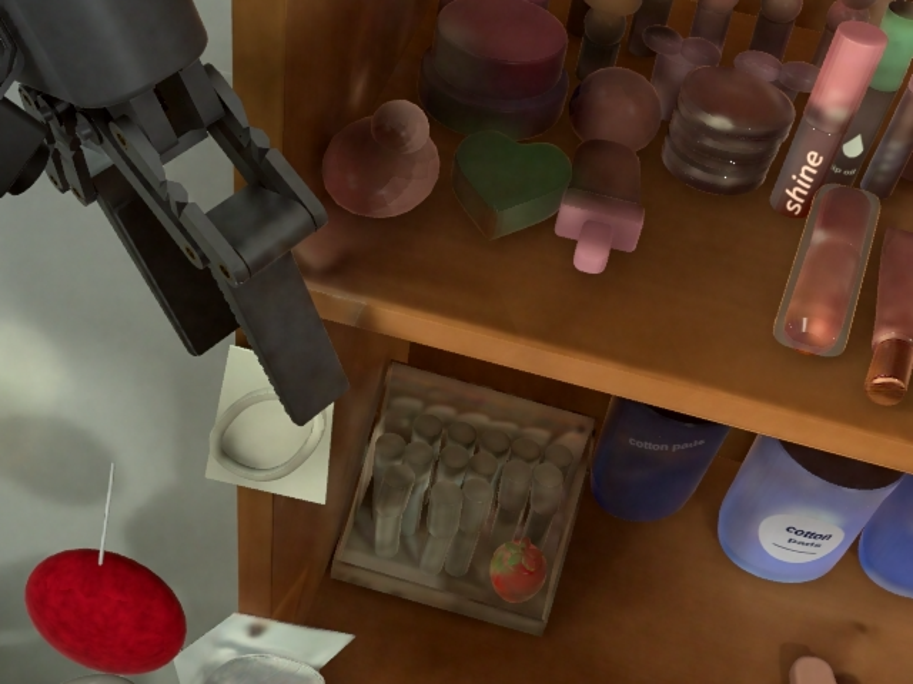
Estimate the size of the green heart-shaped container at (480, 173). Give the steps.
True span ~ 5.2 cm
Edges: (456, 196), (566, 155)
Span in the image = sqrt((566 - 456)**2 + (196 - 155)**2) = 117 px
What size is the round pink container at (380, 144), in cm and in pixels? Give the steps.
True span ~ 4.7 cm
Edges: (331, 195), (429, 138)
Span in the image = sqrt((429 - 331)**2 + (195 - 138)**2) = 113 px
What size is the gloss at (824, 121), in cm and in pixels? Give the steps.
True span ~ 9.4 cm
Edges: (784, 216), (867, 22)
Span in the image = sqrt((867 - 784)**2 + (216 - 22)**2) = 211 px
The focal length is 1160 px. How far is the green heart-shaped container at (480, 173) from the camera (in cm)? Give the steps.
Depth = focal length * true span / span in the image = 1160 * 5.2 / 117 = 51.6 cm
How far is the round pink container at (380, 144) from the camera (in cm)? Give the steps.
Depth = focal length * true span / span in the image = 1160 * 4.7 / 113 = 48.2 cm
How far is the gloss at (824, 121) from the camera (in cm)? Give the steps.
Depth = focal length * true span / span in the image = 1160 * 9.4 / 211 = 51.7 cm
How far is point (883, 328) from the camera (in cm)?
46.6
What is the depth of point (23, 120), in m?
0.305
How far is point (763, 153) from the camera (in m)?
0.526
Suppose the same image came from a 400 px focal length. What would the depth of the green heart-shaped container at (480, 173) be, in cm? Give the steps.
Depth = focal length * true span / span in the image = 400 * 5.2 / 117 = 17.8 cm
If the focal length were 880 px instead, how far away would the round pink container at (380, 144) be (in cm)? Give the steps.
Depth = focal length * true span / span in the image = 880 * 4.7 / 113 = 36.6 cm
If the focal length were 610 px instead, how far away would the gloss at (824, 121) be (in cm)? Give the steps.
Depth = focal length * true span / span in the image = 610 * 9.4 / 211 = 27.2 cm
